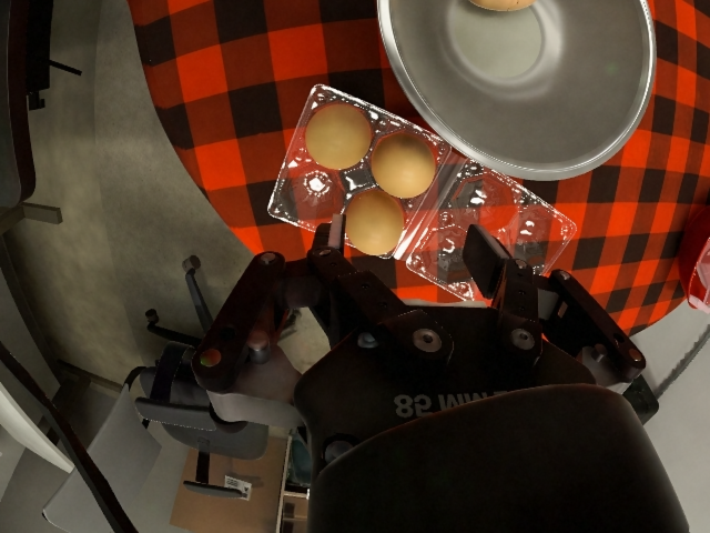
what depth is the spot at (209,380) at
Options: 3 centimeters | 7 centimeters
7 centimeters
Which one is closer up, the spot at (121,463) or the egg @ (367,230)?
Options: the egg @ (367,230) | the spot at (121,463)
the egg @ (367,230)
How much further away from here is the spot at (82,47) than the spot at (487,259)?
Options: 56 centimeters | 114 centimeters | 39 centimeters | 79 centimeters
56 centimeters
